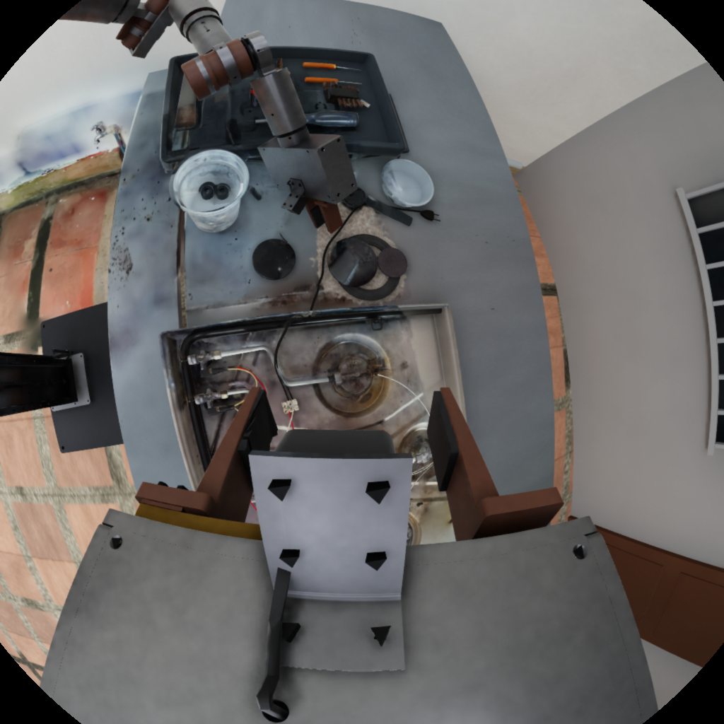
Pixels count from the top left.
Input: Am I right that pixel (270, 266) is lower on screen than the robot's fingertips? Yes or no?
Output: no
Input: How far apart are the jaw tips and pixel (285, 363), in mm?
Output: about 349 mm
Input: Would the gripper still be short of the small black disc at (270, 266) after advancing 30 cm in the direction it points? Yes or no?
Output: yes
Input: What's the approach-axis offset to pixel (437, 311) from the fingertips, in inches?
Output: about 15.7 in
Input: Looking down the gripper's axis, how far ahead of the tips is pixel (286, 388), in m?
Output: about 0.270 m
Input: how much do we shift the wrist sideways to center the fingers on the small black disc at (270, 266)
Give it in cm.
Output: 14.4 cm left
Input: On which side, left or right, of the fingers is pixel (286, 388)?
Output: left
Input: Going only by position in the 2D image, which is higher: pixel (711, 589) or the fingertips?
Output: the fingertips
